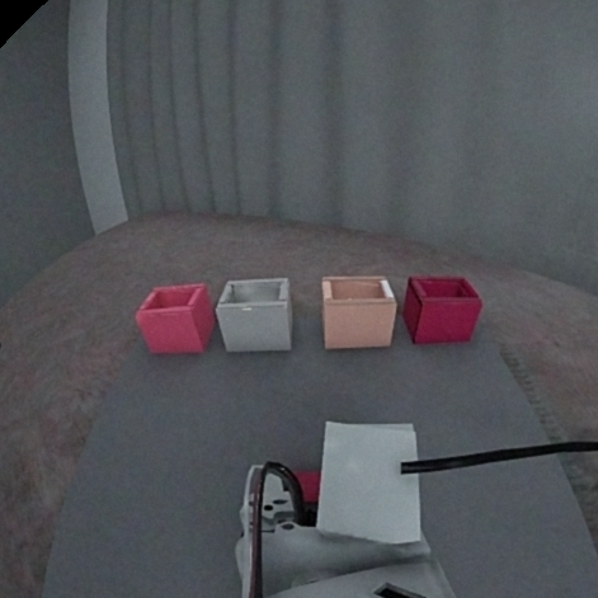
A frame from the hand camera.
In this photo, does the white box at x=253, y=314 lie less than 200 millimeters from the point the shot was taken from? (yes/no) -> no
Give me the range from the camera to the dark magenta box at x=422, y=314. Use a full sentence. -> From the lens, the dark magenta box at x=422, y=314 is about 246 millimeters away.
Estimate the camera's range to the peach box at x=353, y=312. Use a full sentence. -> In this image, the depth of the peach box at x=353, y=312 is roughly 247 millimeters.
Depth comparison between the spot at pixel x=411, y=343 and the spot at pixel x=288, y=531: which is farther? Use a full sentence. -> Of the two, the spot at pixel x=411, y=343 and the spot at pixel x=288, y=531, the farther is the spot at pixel x=411, y=343.
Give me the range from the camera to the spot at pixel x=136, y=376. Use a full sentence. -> As far as I can tell, the spot at pixel x=136, y=376 is 251 millimeters from the camera.
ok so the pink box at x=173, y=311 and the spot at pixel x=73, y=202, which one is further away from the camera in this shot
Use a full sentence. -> When the pink box at x=173, y=311 and the spot at pixel x=73, y=202 are compared by camera distance, the farther is the spot at pixel x=73, y=202.
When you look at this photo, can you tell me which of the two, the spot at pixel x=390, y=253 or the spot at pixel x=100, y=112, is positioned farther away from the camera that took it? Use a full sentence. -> Of the spot at pixel x=390, y=253 and the spot at pixel x=100, y=112, the one farther from the camera is the spot at pixel x=100, y=112.
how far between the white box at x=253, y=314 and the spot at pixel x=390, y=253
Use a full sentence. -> Measured point to point, the white box at x=253, y=314 and the spot at pixel x=390, y=253 are 287 millimeters apart.
